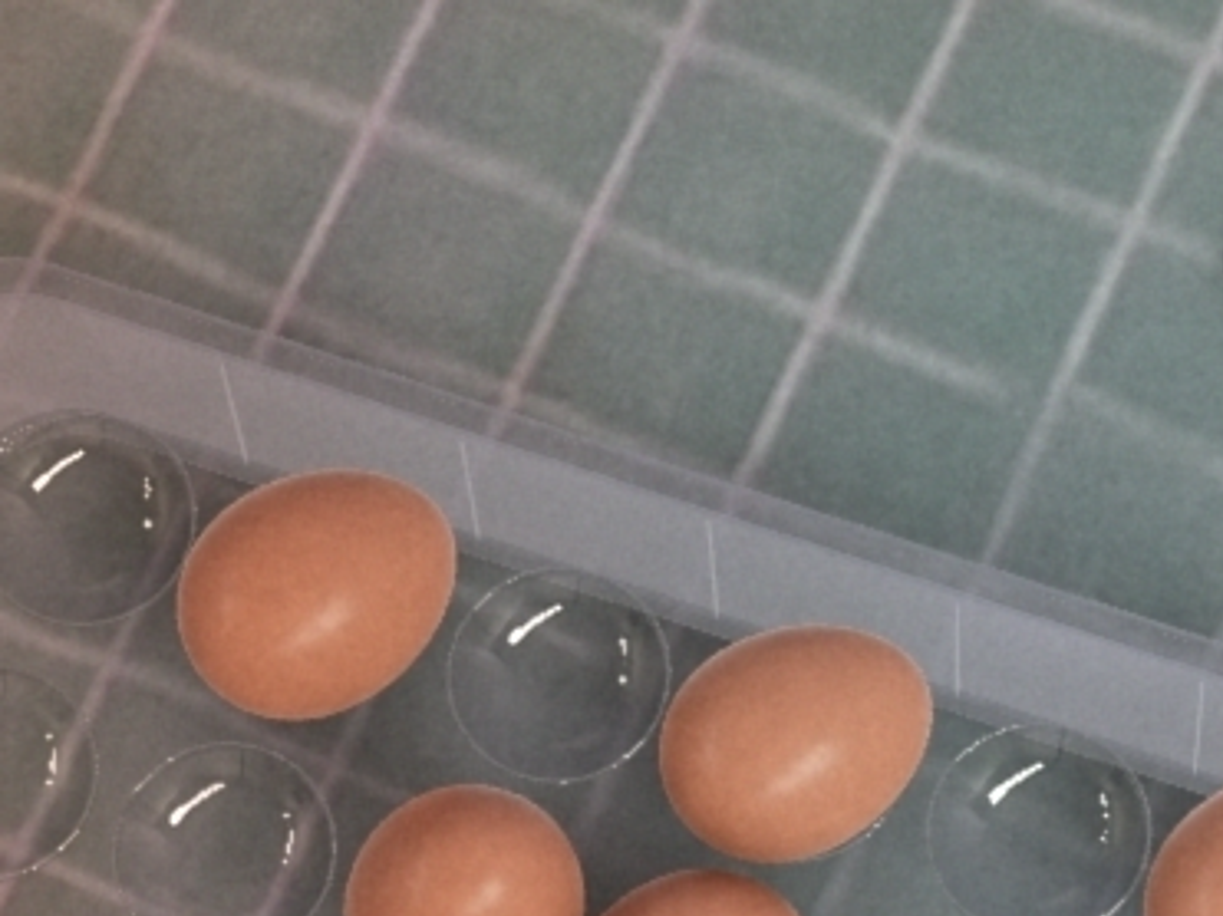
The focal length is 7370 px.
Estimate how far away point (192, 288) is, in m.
1.42
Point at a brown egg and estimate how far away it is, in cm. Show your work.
Pixel: (328, 584)
Edge pixels: (178, 593), (451, 593)
Span in pixels = 451 - 178 = 273 px
Real span ≈ 5.1 cm
Depth = focal length * real span / span in pixels = 7370 * 5.1 / 273 = 137.7 cm
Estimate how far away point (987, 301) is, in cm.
141.4
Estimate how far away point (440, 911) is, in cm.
132.4
